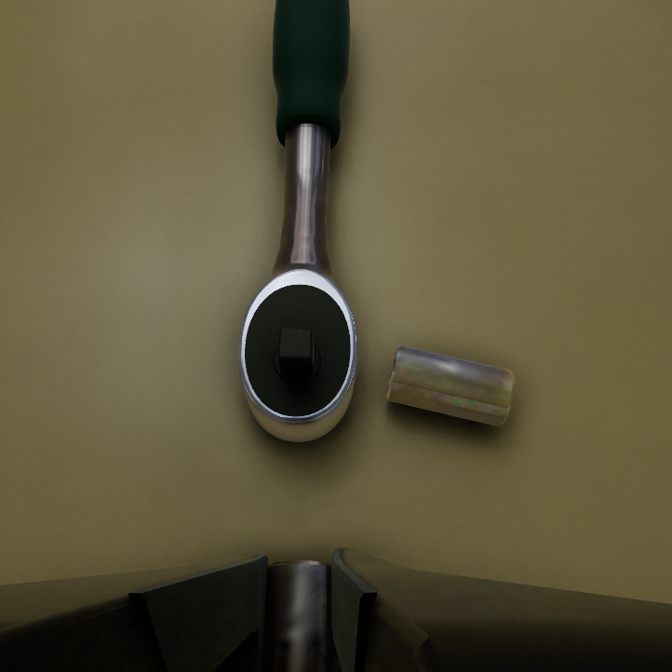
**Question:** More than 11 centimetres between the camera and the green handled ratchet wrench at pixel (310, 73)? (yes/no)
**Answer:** yes

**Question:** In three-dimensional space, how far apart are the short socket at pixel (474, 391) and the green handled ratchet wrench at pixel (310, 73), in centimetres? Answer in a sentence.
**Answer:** distance from the short socket at pixel (474, 391) to the green handled ratchet wrench at pixel (310, 73) is roughly 9.7 centimetres

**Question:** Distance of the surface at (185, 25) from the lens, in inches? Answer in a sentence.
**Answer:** Relative to the camera, the surface at (185, 25) sits at a depth of 7.2 inches.

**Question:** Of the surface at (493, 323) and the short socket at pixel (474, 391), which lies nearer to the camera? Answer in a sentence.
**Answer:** Between the surface at (493, 323) and the short socket at pixel (474, 391), the one that comes first in depth is the short socket at pixel (474, 391).

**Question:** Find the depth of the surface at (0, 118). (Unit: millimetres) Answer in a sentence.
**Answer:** From where the picture was taken, the surface at (0, 118) is about 157 millimetres away.

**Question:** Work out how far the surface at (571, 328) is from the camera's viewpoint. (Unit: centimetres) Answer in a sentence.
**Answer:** The surface at (571, 328) has a depth from the camera of 12.6 centimetres.

